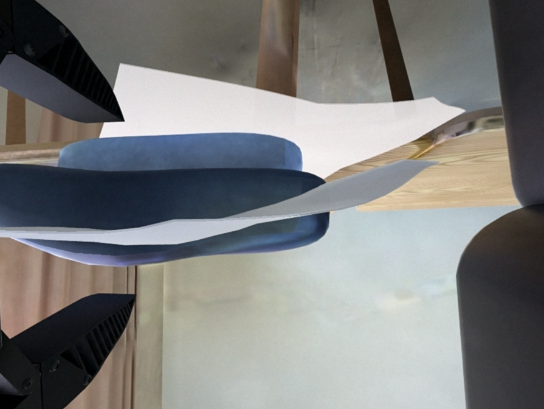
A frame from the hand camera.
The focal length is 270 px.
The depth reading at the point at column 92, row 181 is 4.9 inches.
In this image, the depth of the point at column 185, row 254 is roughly 4.9 inches.
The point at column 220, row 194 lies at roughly 5.0 inches from the camera.
